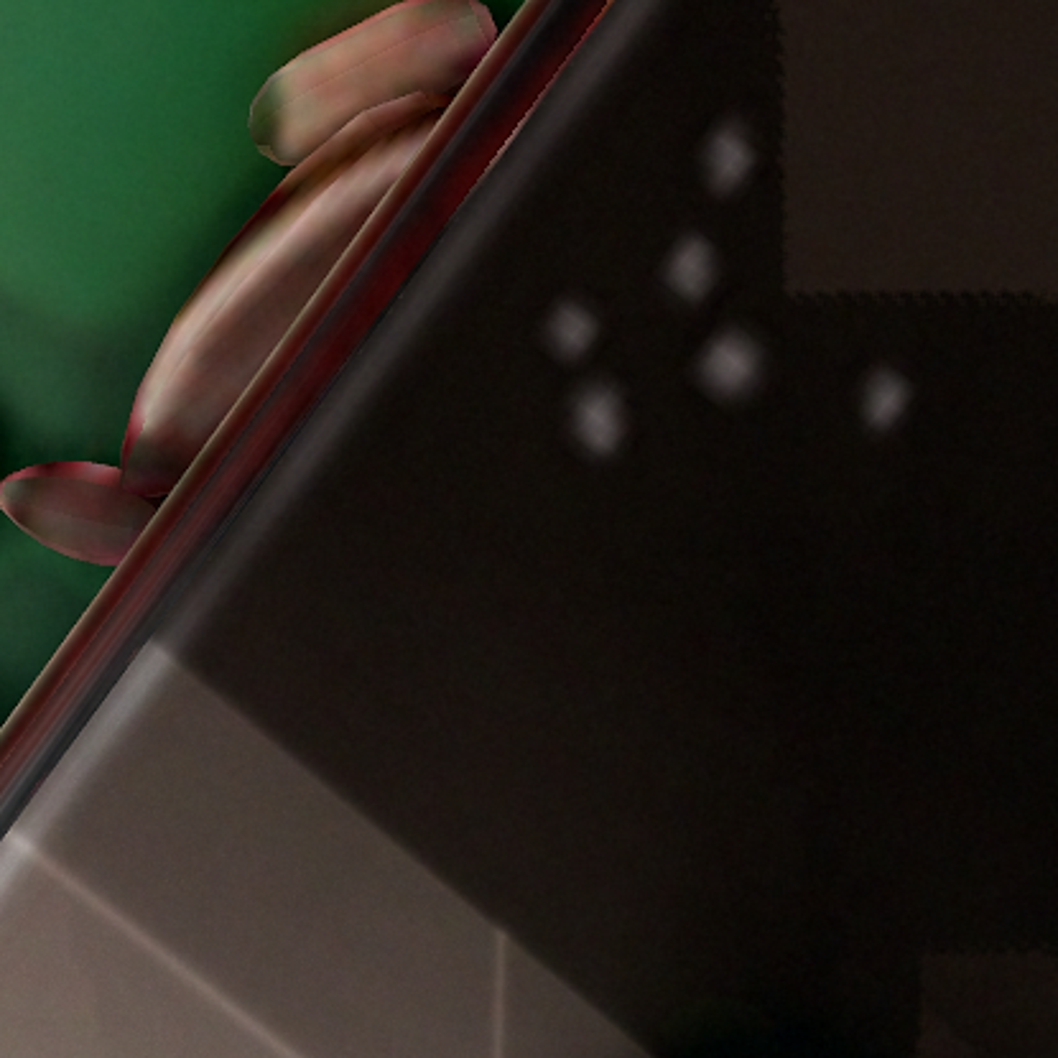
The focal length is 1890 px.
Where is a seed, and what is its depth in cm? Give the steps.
Pixel: (350, 65)
Endpoints: (250, 126), (493, 20)
Apparent size = sqrt((493 - 250)^2 + (126 - 20)^2) = 265 px
Physical size ≈ 1.2 cm
Distance = focal length * physical size / apparent size = 1890 * 1.2 / 265 = 8.6 cm
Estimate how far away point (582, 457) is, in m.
0.079
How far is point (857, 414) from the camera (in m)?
0.079
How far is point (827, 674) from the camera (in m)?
0.082
